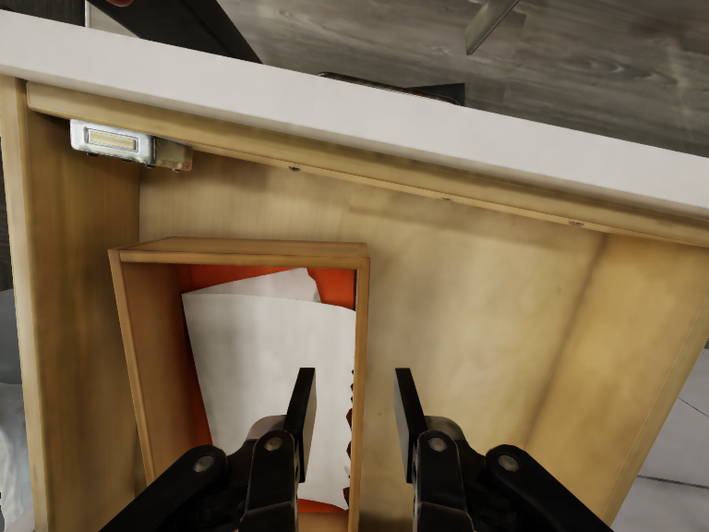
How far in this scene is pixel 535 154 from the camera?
119 millimetres

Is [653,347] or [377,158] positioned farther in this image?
[653,347]

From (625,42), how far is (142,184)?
1217 millimetres

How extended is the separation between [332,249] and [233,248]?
0.06m

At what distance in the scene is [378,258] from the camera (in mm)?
230

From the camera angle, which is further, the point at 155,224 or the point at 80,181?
the point at 155,224

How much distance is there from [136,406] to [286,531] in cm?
19.0

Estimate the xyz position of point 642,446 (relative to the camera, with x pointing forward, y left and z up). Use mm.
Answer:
(178, -175, -110)

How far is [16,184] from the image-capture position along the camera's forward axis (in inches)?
5.70

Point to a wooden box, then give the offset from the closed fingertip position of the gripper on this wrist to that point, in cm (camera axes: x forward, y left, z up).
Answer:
(143, 344), offset (5.7, 13.9, 0.3)

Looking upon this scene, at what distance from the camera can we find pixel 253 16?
803 millimetres

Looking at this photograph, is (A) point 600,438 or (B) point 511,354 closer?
(A) point 600,438

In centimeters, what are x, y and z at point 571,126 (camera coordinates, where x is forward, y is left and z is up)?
(86.0, -63.8, 41.1)

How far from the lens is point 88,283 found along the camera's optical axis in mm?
190

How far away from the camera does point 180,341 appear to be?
9.17 inches

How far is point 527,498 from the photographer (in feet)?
0.24

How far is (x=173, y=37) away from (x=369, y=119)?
353 mm

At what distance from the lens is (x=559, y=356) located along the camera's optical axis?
0.811 feet
